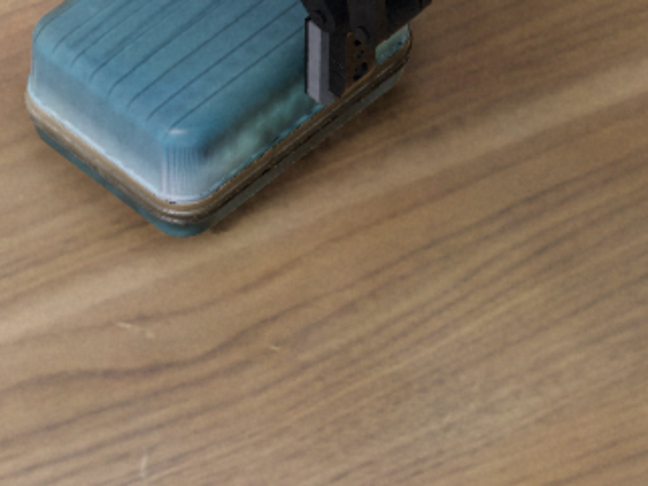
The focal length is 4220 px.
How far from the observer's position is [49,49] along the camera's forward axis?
52.42 inches

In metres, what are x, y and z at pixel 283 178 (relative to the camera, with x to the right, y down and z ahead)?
(-0.013, -0.021, 1.362)

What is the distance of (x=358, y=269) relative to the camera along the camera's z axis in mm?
1338

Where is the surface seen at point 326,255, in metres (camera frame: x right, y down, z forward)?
(0.001, 0.004, 1.342)

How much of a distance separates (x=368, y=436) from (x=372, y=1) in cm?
13.6

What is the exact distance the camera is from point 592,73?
1.393 metres

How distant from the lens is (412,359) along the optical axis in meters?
1.316

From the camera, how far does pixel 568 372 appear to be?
1.313 m

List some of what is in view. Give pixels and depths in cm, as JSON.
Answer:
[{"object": "teal ribbed case", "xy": [99, 170], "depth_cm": 134.7}]

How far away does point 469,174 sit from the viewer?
1364 mm

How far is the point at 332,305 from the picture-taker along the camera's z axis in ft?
4.360

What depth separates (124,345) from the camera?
1317 millimetres
